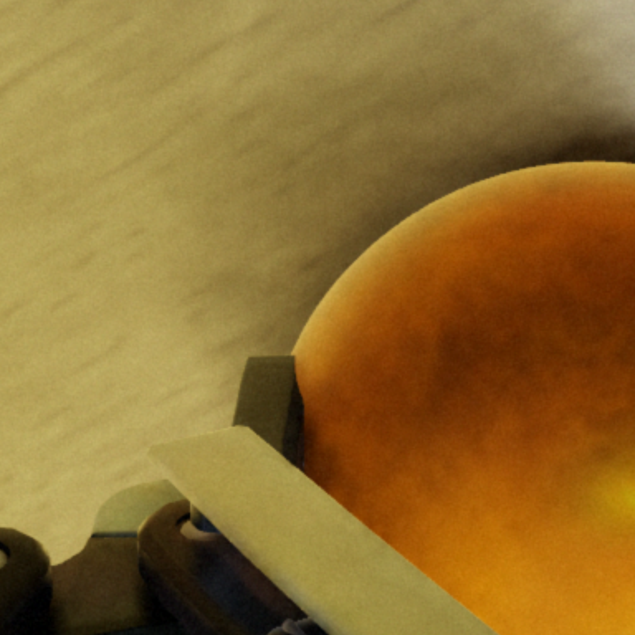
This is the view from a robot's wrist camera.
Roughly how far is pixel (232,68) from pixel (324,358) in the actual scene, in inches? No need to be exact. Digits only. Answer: 2
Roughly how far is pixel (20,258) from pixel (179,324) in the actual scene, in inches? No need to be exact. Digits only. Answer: 1
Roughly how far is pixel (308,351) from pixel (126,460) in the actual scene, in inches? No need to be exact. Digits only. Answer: 2
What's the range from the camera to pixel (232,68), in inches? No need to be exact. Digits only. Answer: 7
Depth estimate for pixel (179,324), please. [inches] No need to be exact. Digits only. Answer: 7
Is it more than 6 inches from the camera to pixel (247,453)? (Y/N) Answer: N.
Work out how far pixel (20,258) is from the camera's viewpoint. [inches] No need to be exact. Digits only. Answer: 7
